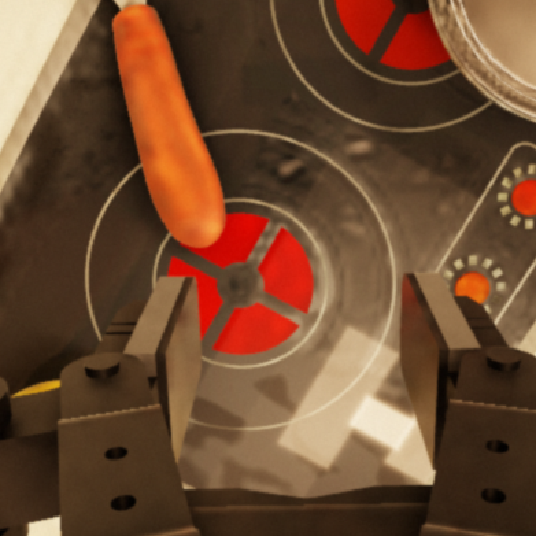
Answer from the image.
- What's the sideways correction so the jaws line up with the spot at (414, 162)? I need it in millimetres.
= 40 right
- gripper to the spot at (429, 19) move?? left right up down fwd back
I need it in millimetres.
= 43 right, 53 up, 124 forward
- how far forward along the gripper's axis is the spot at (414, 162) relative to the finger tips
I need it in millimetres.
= 118
